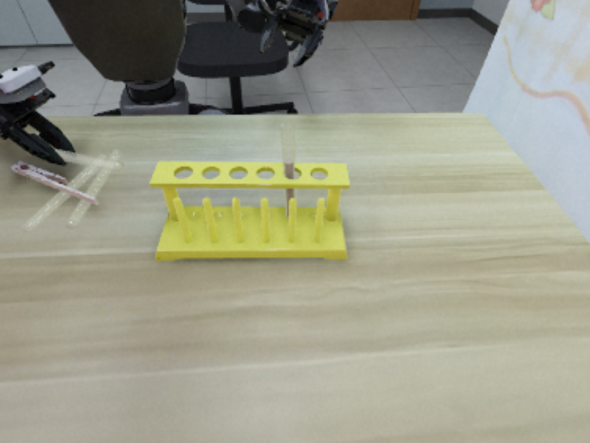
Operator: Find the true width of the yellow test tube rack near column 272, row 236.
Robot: roughly 0.116 m
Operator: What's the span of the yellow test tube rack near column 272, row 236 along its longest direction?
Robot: Roughly 0.217 m at its longest.
